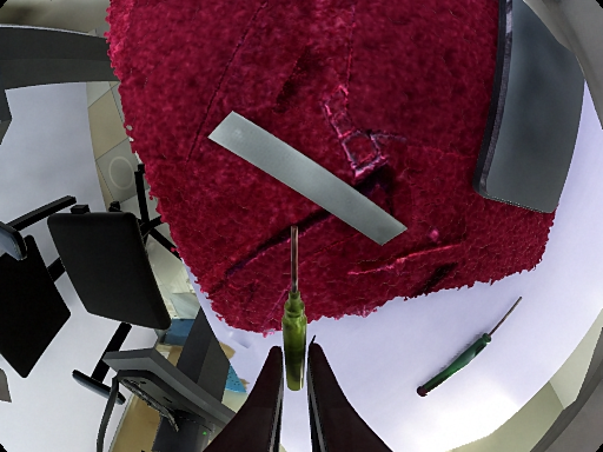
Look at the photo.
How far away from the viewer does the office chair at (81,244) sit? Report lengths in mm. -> 598 millimetres.
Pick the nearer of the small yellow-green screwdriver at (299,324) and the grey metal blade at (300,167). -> The small yellow-green screwdriver.
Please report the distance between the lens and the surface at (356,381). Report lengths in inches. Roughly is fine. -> 8 inches.
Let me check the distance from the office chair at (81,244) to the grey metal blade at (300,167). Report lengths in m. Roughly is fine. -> 0.85 metres.
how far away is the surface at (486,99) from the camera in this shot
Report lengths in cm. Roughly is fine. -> 9 centimetres.
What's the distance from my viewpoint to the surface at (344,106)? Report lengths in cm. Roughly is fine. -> 10 centimetres.
